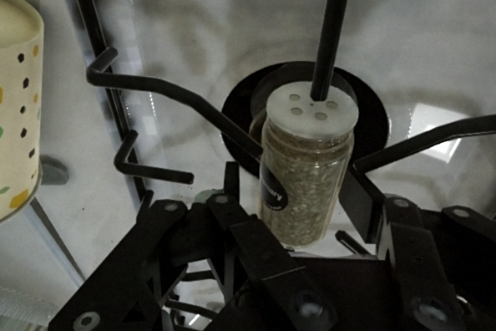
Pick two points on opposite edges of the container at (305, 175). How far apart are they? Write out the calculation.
True size ≈ 3.9 cm
Opposite edges: (259, 178), (339, 191)
Size in pixels = sqrt((339 - 259)^2 + (191 - 178)^2) = 81 px
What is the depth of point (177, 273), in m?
0.112
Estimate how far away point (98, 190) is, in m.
0.244
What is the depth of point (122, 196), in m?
0.242
